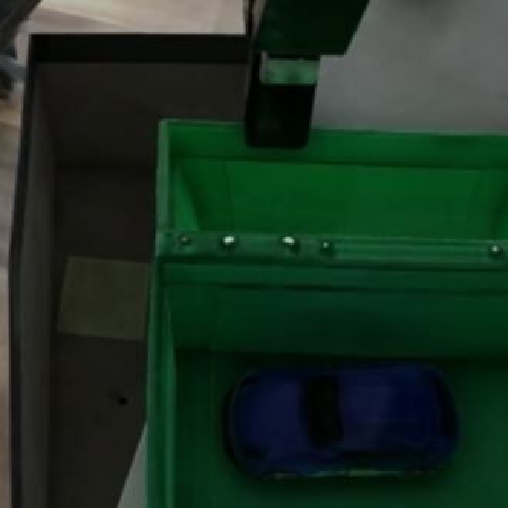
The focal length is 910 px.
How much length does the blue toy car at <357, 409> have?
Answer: 7.0 centimeters
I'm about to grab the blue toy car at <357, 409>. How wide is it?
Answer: 3.3 centimeters
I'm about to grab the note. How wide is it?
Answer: 4.9 centimeters
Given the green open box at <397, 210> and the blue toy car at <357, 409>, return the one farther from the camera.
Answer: The green open box
